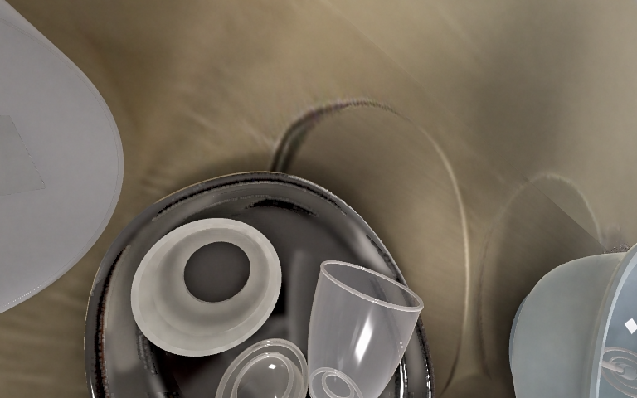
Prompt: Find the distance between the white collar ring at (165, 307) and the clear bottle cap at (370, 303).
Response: 8.1 cm

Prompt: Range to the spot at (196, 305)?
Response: 9.2 cm

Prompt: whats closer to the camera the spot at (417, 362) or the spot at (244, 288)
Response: The spot at (244, 288)

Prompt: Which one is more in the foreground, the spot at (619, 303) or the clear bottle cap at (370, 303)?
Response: The clear bottle cap at (370, 303)

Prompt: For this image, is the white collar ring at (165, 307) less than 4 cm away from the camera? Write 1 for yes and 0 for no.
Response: 0

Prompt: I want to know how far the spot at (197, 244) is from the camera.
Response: 9.3 cm

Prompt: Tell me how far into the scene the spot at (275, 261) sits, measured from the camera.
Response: 8.9 cm

